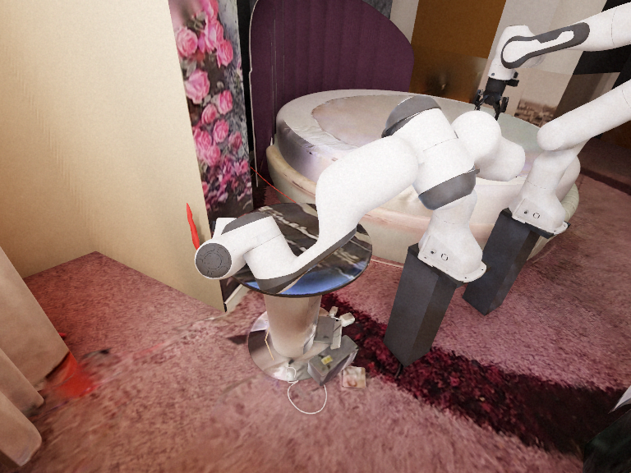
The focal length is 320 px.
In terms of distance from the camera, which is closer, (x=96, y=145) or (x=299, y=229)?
(x=299, y=229)

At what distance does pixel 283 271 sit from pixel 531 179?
1.06 m

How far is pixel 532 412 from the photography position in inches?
43.95

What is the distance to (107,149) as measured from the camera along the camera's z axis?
124.1cm

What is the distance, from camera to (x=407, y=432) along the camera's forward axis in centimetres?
106.0

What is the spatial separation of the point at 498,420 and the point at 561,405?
29.0cm

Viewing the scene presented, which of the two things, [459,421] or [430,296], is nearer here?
[430,296]

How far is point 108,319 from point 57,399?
0.34 meters

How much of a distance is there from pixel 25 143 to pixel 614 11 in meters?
2.10

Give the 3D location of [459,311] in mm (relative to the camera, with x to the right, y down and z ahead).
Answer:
(719, 372, 1507)

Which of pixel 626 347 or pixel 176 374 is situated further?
pixel 626 347

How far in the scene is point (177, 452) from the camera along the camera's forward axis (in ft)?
3.32

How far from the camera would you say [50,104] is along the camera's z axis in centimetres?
126.5

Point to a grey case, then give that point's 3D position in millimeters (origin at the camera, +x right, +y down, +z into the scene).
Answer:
(350, 351), at (143, 446, 1225)

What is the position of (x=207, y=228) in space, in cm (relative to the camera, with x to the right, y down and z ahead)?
(-38.5, -2.8, 119.6)

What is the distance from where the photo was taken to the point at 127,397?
1149mm

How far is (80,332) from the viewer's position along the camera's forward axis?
4.453 feet

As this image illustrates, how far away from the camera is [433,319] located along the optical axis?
3.728 feet
